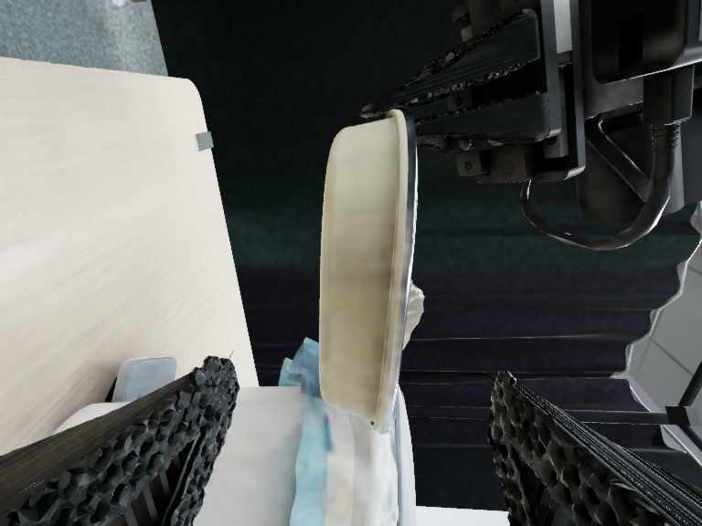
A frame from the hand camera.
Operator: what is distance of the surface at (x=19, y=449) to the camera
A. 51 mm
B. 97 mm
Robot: A. 51 mm
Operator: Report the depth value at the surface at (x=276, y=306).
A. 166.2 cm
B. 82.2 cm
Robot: A. 166.2 cm
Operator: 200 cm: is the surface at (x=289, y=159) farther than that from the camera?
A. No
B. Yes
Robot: A. No
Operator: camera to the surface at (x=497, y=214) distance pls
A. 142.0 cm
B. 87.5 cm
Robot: A. 142.0 cm
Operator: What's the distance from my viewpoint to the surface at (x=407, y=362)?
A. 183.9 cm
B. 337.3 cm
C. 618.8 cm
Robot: A. 183.9 cm
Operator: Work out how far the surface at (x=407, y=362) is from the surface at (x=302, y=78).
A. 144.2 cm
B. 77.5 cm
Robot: A. 144.2 cm
